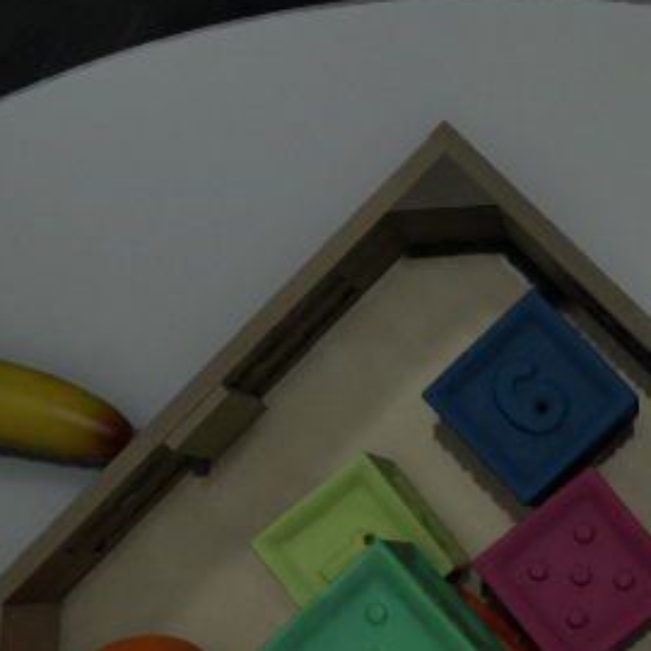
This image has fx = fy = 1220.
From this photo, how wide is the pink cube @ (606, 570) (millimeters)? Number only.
53
